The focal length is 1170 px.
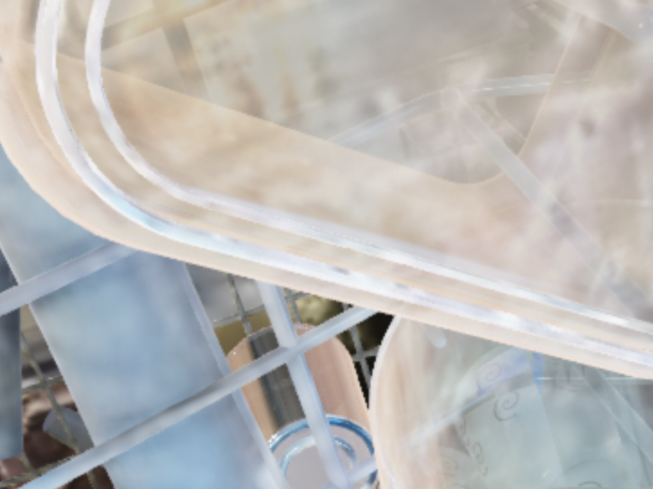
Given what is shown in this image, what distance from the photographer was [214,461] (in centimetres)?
21.2

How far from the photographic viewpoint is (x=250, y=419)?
217mm

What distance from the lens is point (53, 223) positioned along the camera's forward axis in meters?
0.19

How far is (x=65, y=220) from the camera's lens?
0.19 metres

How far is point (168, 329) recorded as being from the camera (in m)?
0.20

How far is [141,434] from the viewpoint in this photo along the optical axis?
0.20 metres

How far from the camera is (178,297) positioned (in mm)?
202

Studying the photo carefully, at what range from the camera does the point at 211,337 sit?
8.24 inches

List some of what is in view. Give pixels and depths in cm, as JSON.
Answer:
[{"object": "rack", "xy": [45, 385], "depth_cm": 56.4}]
